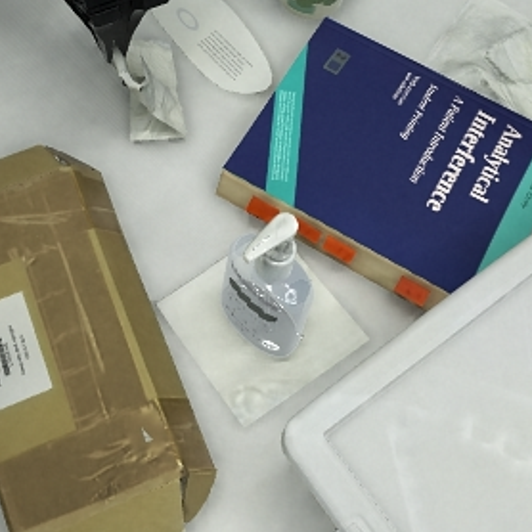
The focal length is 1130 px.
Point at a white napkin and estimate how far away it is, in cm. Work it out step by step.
Location: (157, 117)
Opposite edges: (138, 40), (156, 139)
Apparent span = sqrt((156 - 138)**2 + (139 - 40)**2) = 101 px
True span ~ 9.1 cm
Depth = focal length * true span / apparent span = 1130 * 9.1 / 101 = 101.8 cm
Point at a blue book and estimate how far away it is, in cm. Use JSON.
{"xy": [399, 167], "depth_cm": 92.6}
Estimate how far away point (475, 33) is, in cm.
105.4
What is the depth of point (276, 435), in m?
0.846
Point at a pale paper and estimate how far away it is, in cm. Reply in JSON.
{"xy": [320, 339], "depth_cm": 88.7}
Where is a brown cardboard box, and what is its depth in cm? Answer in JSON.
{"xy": [29, 289], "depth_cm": 82.4}
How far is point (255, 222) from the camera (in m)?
0.935
